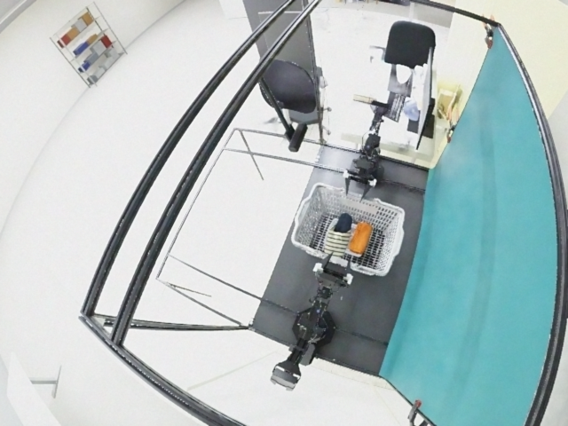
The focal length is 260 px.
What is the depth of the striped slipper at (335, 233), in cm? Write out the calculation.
Physical size ~ 10.8 cm
Endpoints: (328, 231), (349, 237)
Size in the image = sqrt((349 - 328)**2 + (237 - 231)**2) = 22 px
Distance = focal length * physical size / size in the image = 260 * 10.8 / 22 = 127.6 cm
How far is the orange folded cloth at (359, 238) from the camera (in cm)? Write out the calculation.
Physical size ~ 16.0 cm
Endpoints: (355, 252), (366, 222)
Size in the image = sqrt((366 - 355)**2 + (252 - 222)**2) = 32 px
Distance = focal length * physical size / size in the image = 260 * 16.0 / 32 = 130.0 cm
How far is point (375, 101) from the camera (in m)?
1.189
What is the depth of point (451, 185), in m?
0.963
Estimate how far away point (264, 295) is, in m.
1.308
